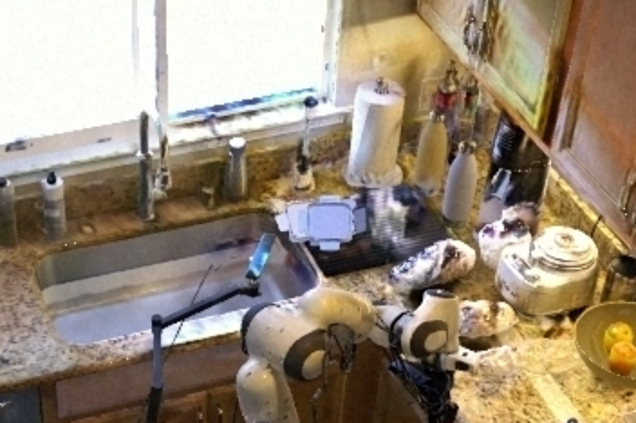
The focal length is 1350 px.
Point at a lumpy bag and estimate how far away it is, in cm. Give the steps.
Location: (445, 259)
Opposite edges: (386, 278), (474, 252)
Size in pixels = sqrt((474 - 386)^2 + (278 - 252)^2) = 92 px
Physical size ≈ 25.3 cm
Distance from the camera = focal length * physical size / size in pixels = 1350 * 25.3 / 92 = 371.2 cm
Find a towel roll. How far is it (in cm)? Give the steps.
Location: (378, 114)
Opposite edges: (352, 130), (399, 135)
Size in pixels = sqrt((399 - 352)^2 + (135 - 130)^2) = 47 px
Physical size ≈ 13.8 cm
Distance from the camera = focal length * physical size / size in pixels = 1350 * 13.8 / 47 = 396.4 cm
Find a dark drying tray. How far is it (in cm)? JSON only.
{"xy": [411, 232], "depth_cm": 386.4}
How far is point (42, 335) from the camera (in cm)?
360.7
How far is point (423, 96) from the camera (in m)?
4.085
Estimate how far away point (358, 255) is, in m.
3.797
